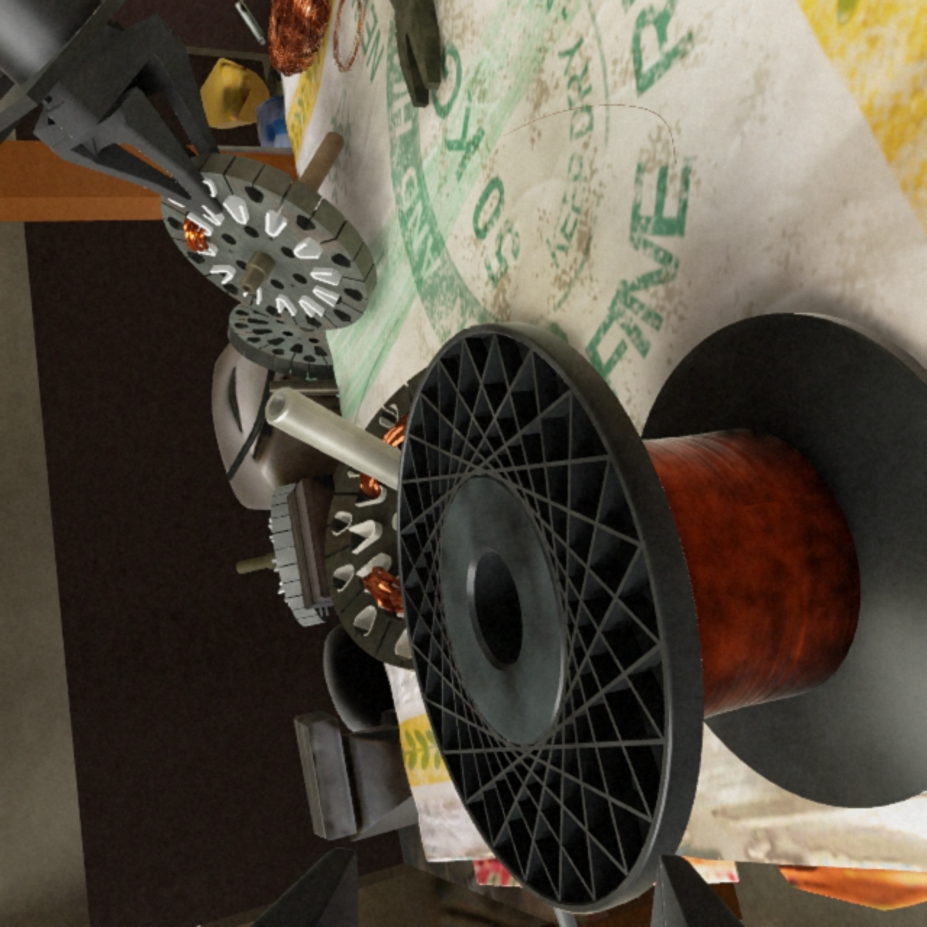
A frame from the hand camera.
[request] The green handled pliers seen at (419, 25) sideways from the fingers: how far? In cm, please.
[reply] Left: 5.4 centimeters.
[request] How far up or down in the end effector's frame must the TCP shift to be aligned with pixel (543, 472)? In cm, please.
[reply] Up: 3.1 centimeters.
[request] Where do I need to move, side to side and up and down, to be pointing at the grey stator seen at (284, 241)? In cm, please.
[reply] Left: 13.5 centimeters, up: 5.9 centimeters.
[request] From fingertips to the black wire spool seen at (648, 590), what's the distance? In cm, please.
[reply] 5.6 centimeters.
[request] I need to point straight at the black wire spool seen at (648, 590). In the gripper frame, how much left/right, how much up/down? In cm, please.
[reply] Right: 2.2 centimeters, up: 1.9 centimeters.
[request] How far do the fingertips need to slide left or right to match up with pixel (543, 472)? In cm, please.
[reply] Right: 0.4 centimeters.
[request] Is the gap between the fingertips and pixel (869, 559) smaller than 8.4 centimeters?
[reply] No.
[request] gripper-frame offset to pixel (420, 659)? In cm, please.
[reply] Left: 2.8 centimeters, down: 4.0 centimeters, forward: 12.1 centimeters.
